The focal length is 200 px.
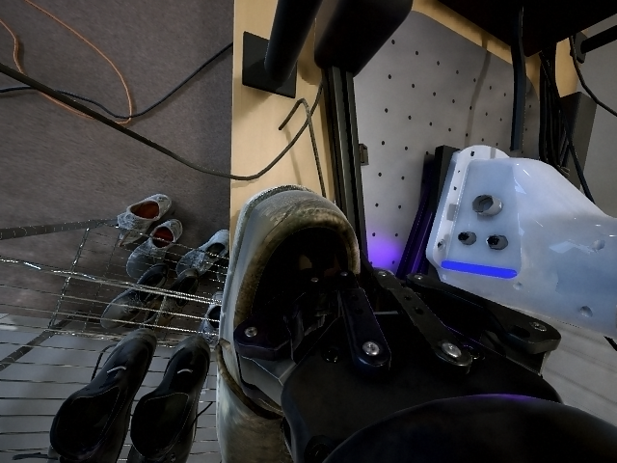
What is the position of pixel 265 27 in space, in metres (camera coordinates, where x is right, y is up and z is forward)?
(-0.043, 0.206, 0.205)

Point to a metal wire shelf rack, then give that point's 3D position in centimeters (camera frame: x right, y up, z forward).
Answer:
[11, 359], at (-79.3, -34.1, 54.0)

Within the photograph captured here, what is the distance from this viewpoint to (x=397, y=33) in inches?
9.99

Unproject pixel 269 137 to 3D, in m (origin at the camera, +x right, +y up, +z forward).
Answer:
(-0.042, 0.102, 0.219)

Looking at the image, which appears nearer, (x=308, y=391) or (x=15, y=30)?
(x=308, y=391)

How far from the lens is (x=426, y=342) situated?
7.0 cm

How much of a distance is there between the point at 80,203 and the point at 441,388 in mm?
1155

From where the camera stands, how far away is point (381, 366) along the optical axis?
2.43 inches

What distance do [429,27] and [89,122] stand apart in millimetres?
1092

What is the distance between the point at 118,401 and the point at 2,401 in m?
0.510

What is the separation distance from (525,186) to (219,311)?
0.918 m

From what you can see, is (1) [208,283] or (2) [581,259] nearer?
(2) [581,259]

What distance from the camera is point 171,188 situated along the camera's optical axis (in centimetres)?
86.3

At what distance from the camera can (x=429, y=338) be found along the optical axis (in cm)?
7.1

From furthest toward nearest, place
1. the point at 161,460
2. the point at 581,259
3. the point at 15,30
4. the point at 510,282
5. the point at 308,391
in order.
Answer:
the point at 15,30, the point at 161,460, the point at 510,282, the point at 581,259, the point at 308,391

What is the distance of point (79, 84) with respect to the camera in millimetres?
729

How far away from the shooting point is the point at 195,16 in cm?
82.5

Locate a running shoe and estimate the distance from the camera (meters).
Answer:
(150,205), 0.819 meters

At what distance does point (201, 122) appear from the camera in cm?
87.5

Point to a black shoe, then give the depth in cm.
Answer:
(188,367), 34.6 cm
